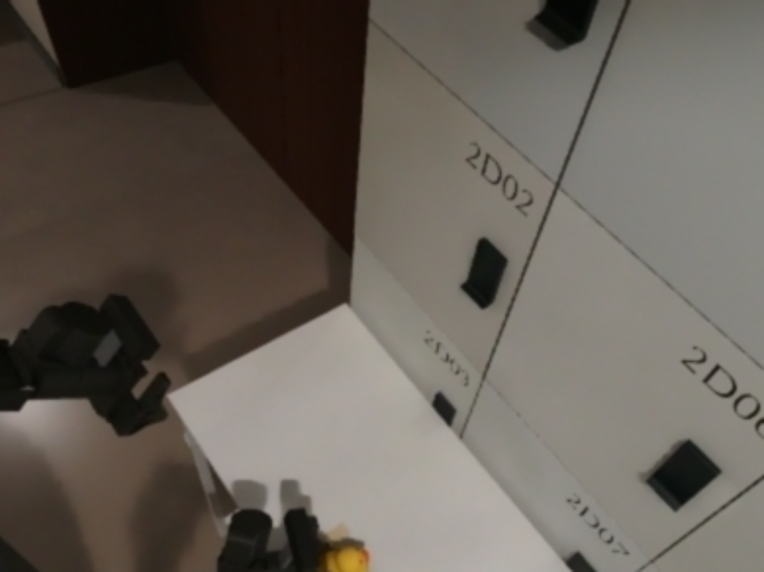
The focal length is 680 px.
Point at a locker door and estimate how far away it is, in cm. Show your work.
Location: (690, 437)
Endpoints: (517, 294), (740, 493)
Size in pixels = √((740 - 517)² + (493 - 294)²) = 299 px
Physical size ≈ 37.6 cm
Distance from the camera = focal length · physical size / size in pixels = 680 · 37.6 / 299 = 85.5 cm
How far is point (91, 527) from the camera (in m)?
1.814
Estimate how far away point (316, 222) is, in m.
2.585
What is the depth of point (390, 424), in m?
1.300
